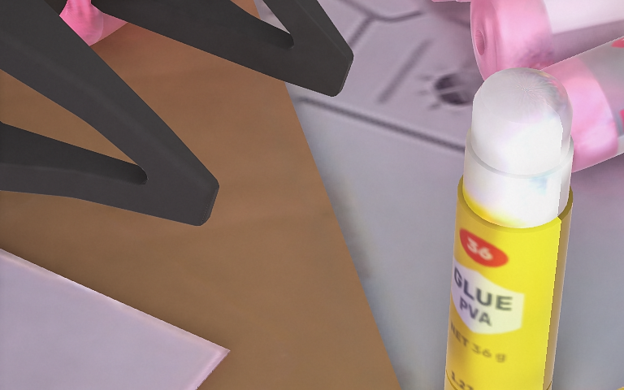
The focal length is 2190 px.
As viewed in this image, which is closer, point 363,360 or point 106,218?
point 363,360

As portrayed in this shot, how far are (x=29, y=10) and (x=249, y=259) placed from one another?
10.2cm

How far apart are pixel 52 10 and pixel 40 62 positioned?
1.3 centimetres

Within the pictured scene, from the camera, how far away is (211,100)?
589 millimetres

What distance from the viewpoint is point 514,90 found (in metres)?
0.45

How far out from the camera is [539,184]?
452mm

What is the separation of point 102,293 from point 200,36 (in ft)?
0.22

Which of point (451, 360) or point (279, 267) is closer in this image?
point (451, 360)

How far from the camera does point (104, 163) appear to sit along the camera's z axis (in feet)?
1.62

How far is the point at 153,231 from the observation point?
0.55m

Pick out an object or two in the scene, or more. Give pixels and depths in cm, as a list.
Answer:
- yellow glue stick [517, 193]: 45.3 cm

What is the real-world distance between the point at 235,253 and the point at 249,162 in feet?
0.11

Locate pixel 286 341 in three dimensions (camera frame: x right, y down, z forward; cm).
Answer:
(-0.6, 3.5, 52.3)

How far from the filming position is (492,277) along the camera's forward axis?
0.47m

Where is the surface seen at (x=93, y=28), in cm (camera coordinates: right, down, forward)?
(-5.9, -4.5, 59.4)

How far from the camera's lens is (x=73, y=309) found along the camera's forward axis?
0.53 m

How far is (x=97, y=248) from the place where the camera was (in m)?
0.55

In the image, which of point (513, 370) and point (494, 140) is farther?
point (513, 370)
